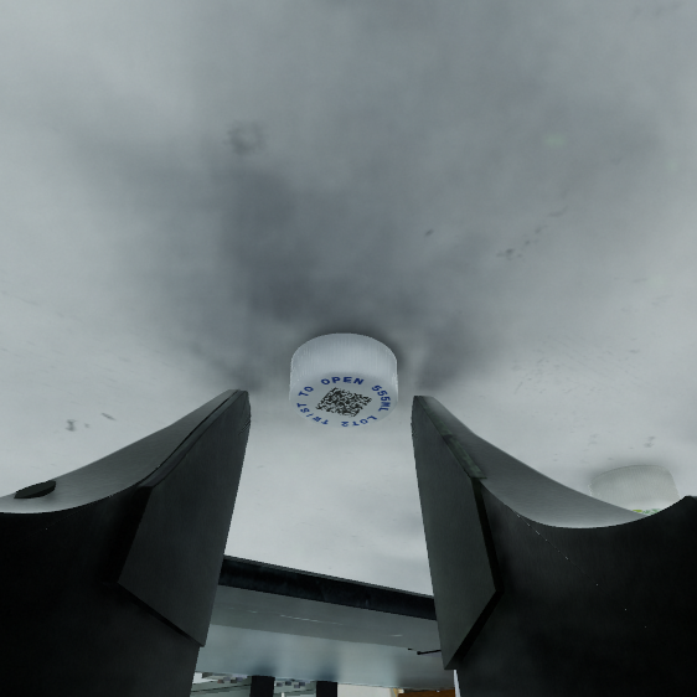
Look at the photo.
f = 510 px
(1) What's the depth to the point at (554, 27)?
Solution: 7.7cm
(2) Kindly provide the distance between the point at (473, 239) and the point at (253, 153).
Solution: 4.9cm
(3) Tell me: the point at (504, 366) or the point at (473, 239), which is nearer the camera?
Solution: The point at (473, 239)
(4) Give me the depth of the point at (612, 308).
Solution: 12.6cm
(5) Is the point at (489, 515) nearer to the point the photo was taken from than the point at (357, 325)? Return a boolean.
Solution: True
(6) how far away is the point at (357, 325) from the point at (504, 366)
Solution: 4.6cm
(7) How far off is the point at (253, 153) from whoever took this picture?
Solution: 9.3cm
(8) I'm wondering how far the point at (489, 515) is from the point at (612, 308).
Solution: 7.3cm
